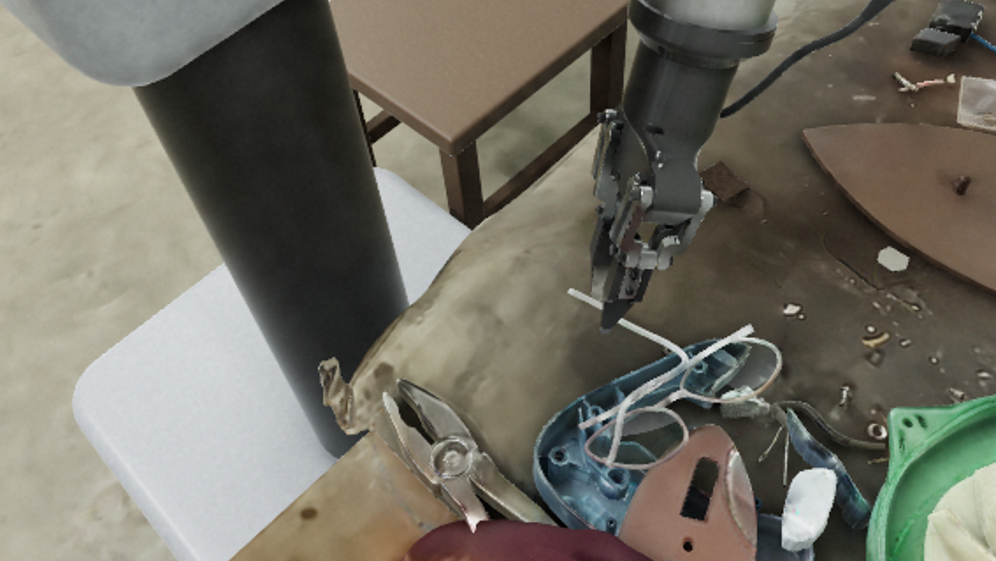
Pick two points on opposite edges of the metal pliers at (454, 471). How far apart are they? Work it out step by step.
Real span ≈ 3.9 cm
Edge pixels: (432, 492), (478, 450)
Apparent span = √((478 - 432)² + (492 - 450)²) = 62 px
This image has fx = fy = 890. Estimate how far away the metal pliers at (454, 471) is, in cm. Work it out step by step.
Distance = focal length · real span / apparent span = 890 · 3.9 / 62 = 56.0 cm
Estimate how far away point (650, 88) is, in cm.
43.0
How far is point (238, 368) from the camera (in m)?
0.979
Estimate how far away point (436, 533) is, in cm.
53.4
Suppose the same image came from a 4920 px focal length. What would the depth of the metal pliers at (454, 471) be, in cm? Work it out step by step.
Distance = focal length · real span / apparent span = 4920 · 3.9 / 62 = 309.5 cm
